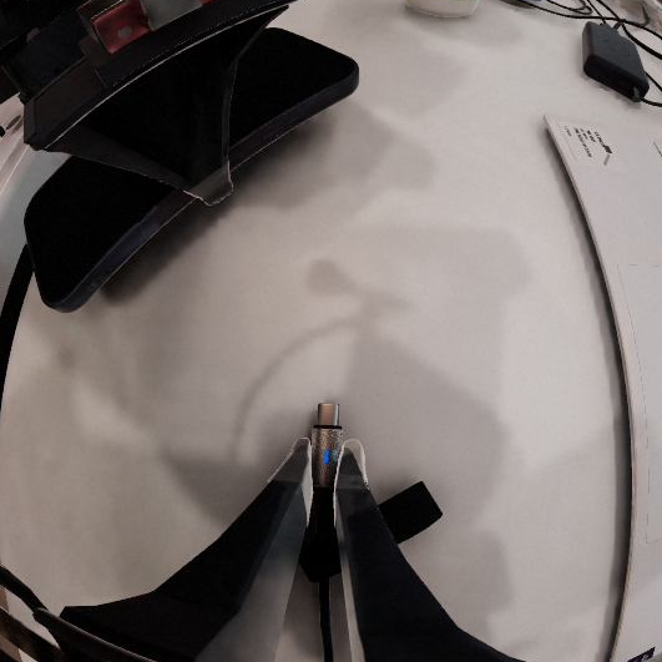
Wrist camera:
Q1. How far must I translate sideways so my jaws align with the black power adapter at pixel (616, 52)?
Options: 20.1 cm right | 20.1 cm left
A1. 20.1 cm right

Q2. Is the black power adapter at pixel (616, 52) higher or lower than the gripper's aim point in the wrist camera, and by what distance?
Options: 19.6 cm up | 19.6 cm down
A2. 19.6 cm up

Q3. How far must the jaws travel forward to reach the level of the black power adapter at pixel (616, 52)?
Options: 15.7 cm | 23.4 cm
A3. 15.7 cm

